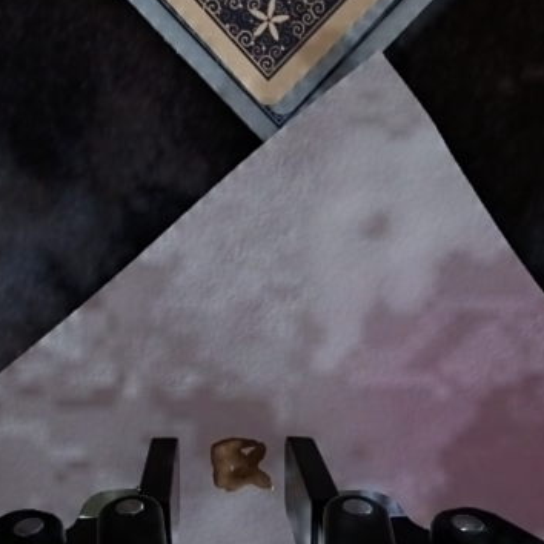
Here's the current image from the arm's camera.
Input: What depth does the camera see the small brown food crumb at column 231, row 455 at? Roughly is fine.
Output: 0.15m.
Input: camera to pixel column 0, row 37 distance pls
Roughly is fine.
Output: 0.14m.
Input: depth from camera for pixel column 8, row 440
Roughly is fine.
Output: 0.15m.
